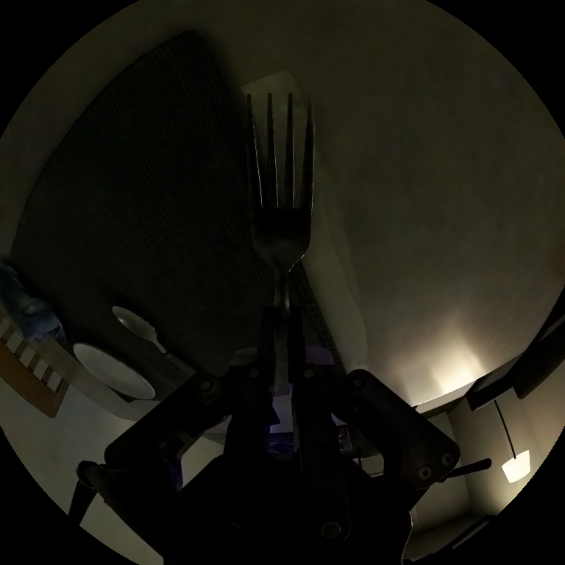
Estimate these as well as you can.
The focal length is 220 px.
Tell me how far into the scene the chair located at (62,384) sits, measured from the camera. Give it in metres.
Around 0.384 metres.
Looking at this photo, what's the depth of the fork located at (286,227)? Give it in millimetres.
Around 90 millimetres.
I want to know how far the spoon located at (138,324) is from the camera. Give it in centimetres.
Around 17.0 centimetres.
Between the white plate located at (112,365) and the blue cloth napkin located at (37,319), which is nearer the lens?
The blue cloth napkin.
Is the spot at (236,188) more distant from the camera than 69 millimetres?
Yes.
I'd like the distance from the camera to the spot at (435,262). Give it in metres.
Around 0.135 metres.
